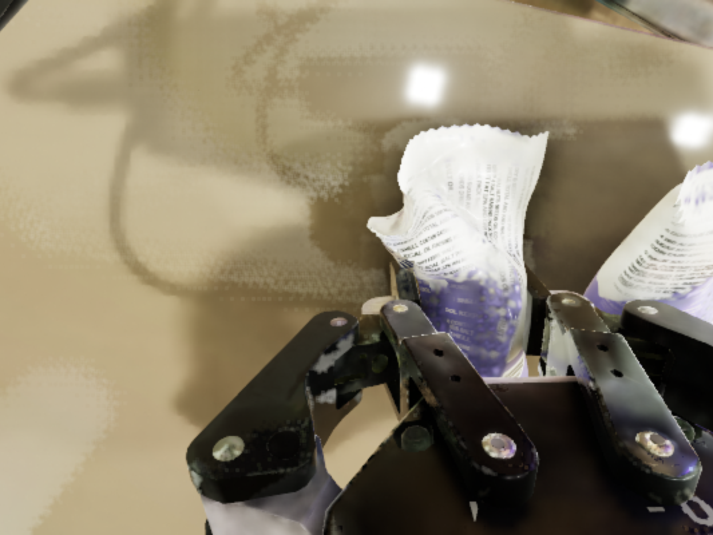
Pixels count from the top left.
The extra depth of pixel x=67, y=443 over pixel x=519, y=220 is 2.4 inches.
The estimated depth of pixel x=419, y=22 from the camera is 5.4 inches.
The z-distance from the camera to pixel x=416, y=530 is 2.5 inches.
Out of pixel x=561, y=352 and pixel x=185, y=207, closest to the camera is pixel x=561, y=352.
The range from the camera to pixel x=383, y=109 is 5.8 inches.
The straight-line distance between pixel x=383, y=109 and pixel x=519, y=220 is 2.4 inches.
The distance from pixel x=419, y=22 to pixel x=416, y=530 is 5.6 inches.
